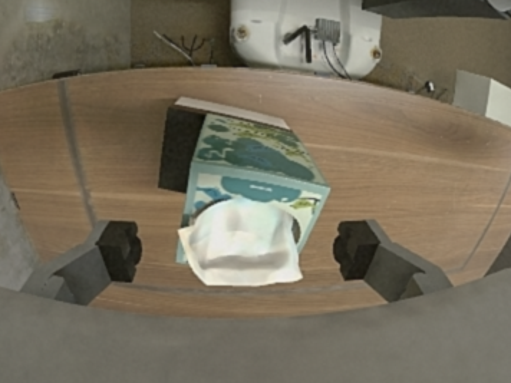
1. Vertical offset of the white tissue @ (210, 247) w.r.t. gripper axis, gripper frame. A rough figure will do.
down 0.07 m
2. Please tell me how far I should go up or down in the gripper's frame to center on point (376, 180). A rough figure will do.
down 0.12 m
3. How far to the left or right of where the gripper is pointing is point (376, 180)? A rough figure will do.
right 0.27 m
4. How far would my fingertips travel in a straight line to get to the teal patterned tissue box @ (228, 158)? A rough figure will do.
0.11 m
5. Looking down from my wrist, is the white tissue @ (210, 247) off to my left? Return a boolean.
true
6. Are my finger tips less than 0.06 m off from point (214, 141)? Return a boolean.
false
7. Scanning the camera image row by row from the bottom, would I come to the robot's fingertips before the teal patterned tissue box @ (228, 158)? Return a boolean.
true
